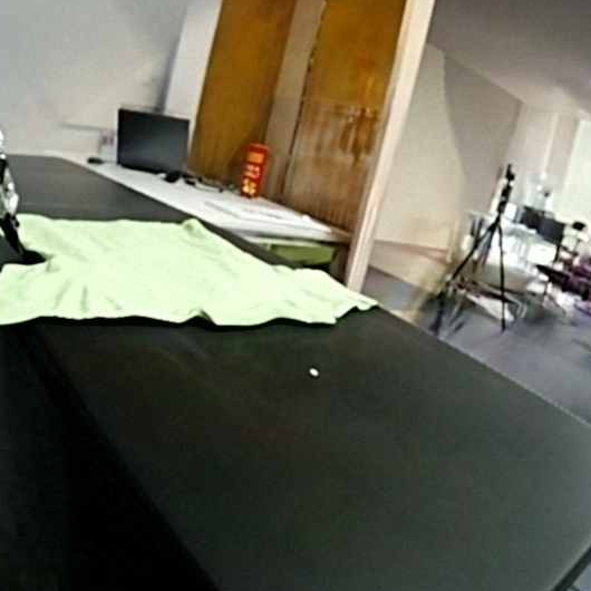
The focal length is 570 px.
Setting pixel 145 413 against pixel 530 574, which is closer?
pixel 530 574

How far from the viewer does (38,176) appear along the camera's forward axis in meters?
1.664

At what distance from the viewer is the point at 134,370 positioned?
507mm

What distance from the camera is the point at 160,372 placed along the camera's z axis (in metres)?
0.515

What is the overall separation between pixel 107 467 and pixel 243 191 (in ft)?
6.175

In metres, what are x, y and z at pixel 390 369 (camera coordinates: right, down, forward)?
(0.114, 0.087, 0.673)

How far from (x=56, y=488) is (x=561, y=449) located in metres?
0.529

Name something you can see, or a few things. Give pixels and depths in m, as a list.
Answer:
- laptop (161,147): 2.321 m

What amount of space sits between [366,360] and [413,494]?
27.7cm

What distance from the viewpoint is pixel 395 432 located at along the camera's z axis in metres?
0.513

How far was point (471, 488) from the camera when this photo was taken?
443 mm

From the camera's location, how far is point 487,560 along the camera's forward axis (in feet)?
1.154

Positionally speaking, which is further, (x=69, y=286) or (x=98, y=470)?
(x=69, y=286)

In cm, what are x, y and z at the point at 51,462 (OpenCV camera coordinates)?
(-23.2, 15.4, 49.2)

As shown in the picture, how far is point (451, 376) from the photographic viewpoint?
0.705m

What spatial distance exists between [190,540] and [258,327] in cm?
41.0

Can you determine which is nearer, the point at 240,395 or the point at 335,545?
the point at 335,545

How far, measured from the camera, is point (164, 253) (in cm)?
94.5
